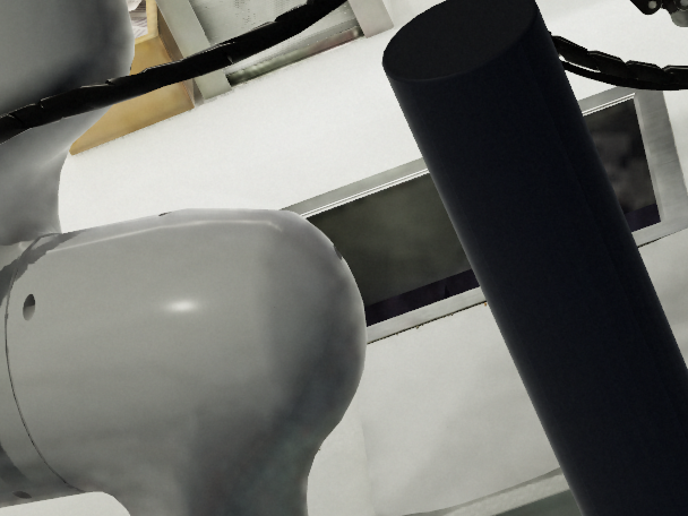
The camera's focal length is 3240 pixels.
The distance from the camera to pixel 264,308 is 1.28 metres.
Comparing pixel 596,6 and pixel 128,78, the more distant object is pixel 596,6.
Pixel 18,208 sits 1.36 metres from the camera.
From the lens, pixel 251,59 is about 2.18 metres away.
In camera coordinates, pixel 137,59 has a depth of 2.16 metres.
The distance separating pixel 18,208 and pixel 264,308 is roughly 0.14 metres.
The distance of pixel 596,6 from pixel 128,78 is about 0.81 metres.
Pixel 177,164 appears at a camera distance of 2.12 metres.
